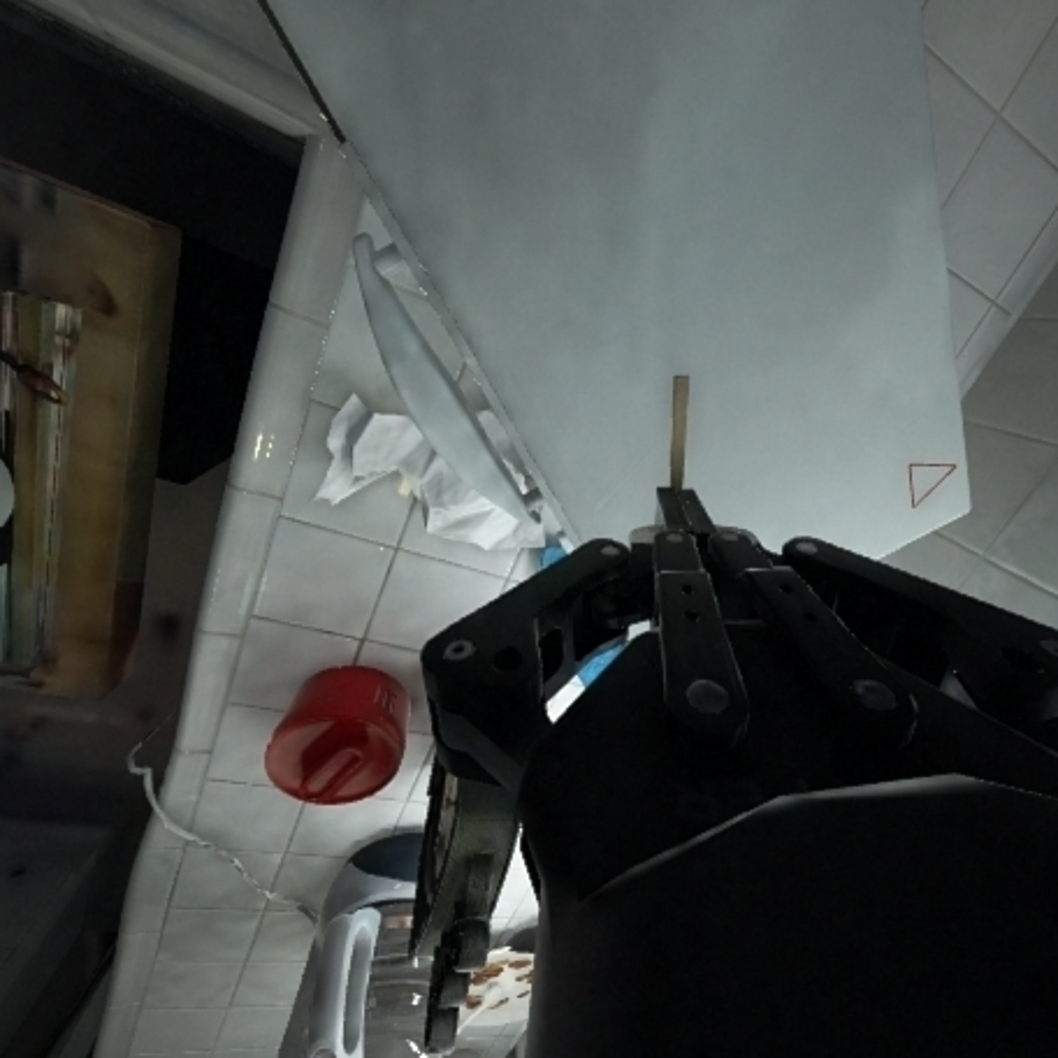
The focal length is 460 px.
How wide is the red round container seen at (x=302, y=762) where the fingers would close on it?
12 cm
how far away is the red round container seen at (x=302, y=762) from the camera in this shot
43 cm
distance camera the dark table clock seen at (x=453, y=859)
33 cm
